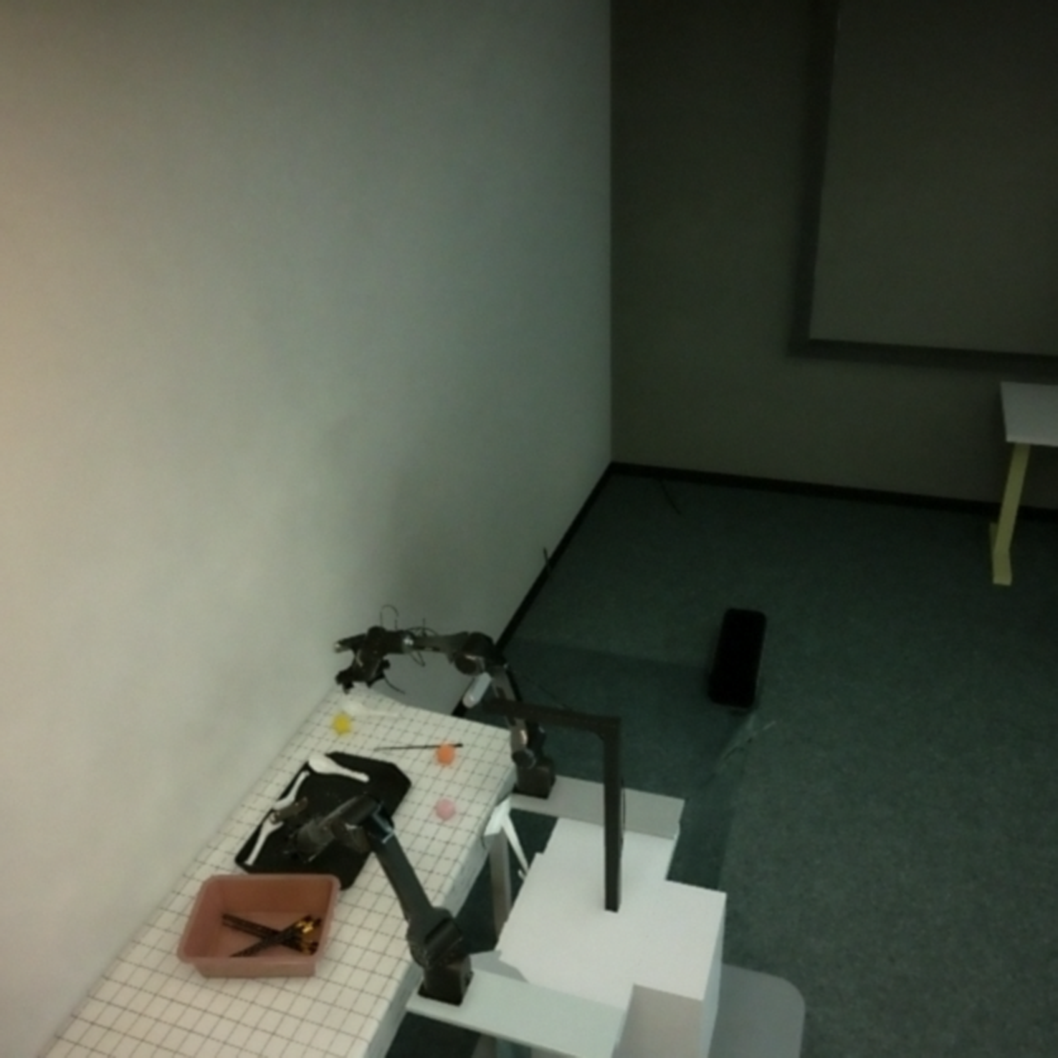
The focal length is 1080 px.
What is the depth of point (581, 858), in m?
2.485
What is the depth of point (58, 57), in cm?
181.4
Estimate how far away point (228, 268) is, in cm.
234.3
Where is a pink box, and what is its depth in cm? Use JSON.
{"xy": [252, 891], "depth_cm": 235.8}
